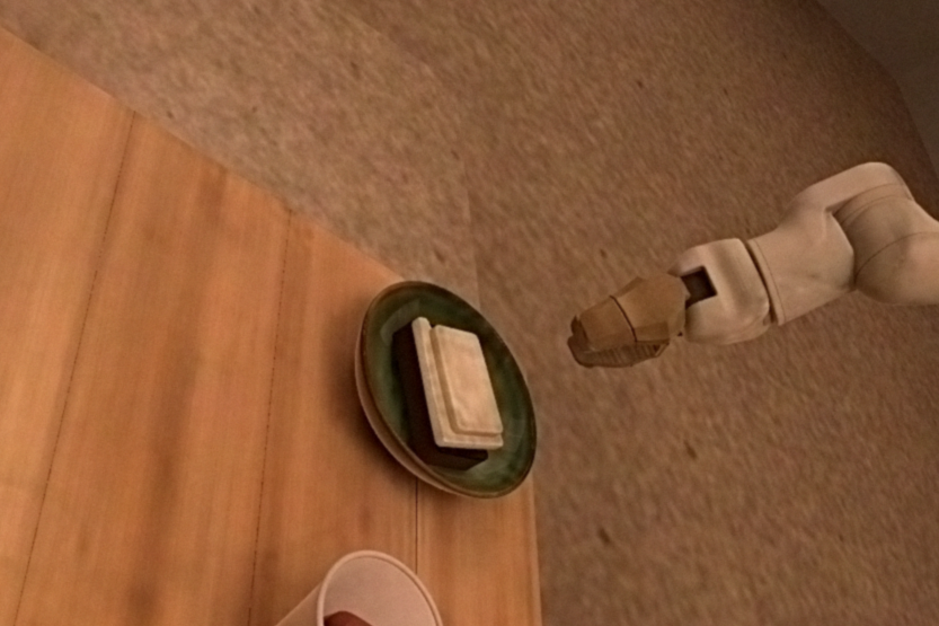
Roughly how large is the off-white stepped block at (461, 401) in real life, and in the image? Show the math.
True span ≈ 10.7 cm
Endpoints: (447, 327), (471, 448)
Apparent span = √((471 - 447)² + (448 - 327)²) = 123 px
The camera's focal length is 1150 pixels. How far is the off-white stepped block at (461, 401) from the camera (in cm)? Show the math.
Distance = focal length · true span / apparent span = 1150 · 10.7 / 123 = 100.0 cm
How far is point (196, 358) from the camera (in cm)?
85.8
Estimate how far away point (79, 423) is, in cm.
75.7
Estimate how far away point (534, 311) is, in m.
2.139
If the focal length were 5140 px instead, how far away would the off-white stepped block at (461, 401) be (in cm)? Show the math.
Distance = focal length · true span / apparent span = 5140 · 10.7 / 123 = 447.1 cm
